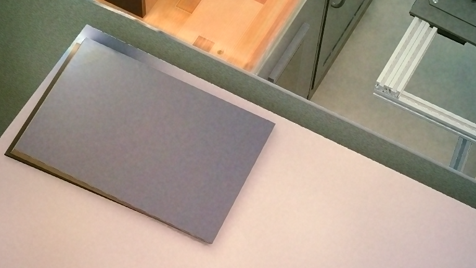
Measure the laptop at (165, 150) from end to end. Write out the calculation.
Physical size ≈ 30.7 cm
Edge pixels: (42, 94), (242, 186)
Size in the image = √((242 - 42)² + (186 - 94)²) = 220 px
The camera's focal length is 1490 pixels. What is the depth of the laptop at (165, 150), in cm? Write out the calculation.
Distance from the camera = focal length × physical size / size in the image = 1490 × 30.7 / 220 = 207.9 cm
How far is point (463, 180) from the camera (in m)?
2.02
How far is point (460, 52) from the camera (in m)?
3.05
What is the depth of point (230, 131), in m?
2.04
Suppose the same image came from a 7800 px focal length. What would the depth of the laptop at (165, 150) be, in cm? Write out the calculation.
Distance from the camera = focal length × physical size / size in the image = 7800 × 30.7 / 220 = 1088.5 cm
